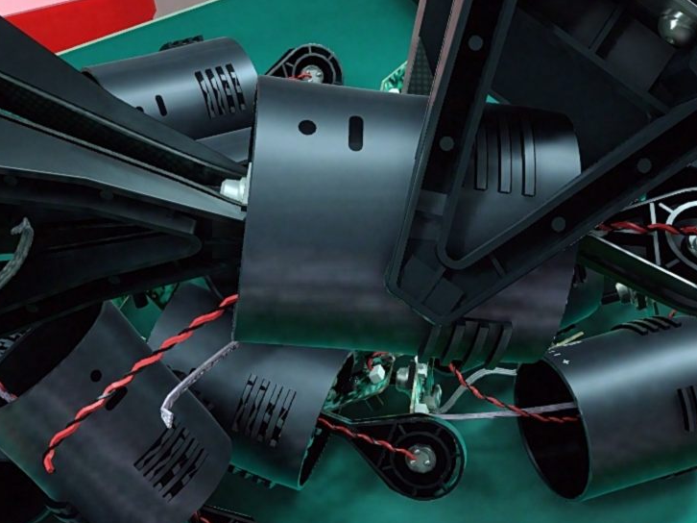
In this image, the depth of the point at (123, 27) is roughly 106 cm.
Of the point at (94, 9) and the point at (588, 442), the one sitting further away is the point at (94, 9).
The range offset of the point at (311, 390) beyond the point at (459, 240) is 18 cm.
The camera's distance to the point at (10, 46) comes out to 25 cm.
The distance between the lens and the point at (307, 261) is 23 cm.
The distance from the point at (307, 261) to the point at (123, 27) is 87 cm.
